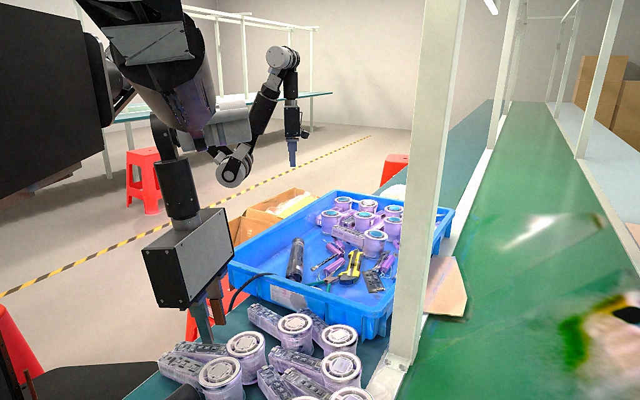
[request] which one is more distant the dark grey cylinder at (x=296, y=264) or the surface at (x=40, y=54)
(a) the dark grey cylinder at (x=296, y=264)
(b) the surface at (x=40, y=54)
[reply] (a)
[request] which one is more distant the surface at (x=257, y=352) or the surface at (x=316, y=308)
(a) the surface at (x=257, y=352)
(b) the surface at (x=316, y=308)
[reply] (b)
[request] which one is more distant the surface at (x=391, y=300) or the surface at (x=285, y=90)
(a) the surface at (x=391, y=300)
(b) the surface at (x=285, y=90)
[reply] (b)
[request] which one is more distant the surface at (x=404, y=392) or the surface at (x=330, y=201)
(a) the surface at (x=404, y=392)
(b) the surface at (x=330, y=201)
[reply] (b)
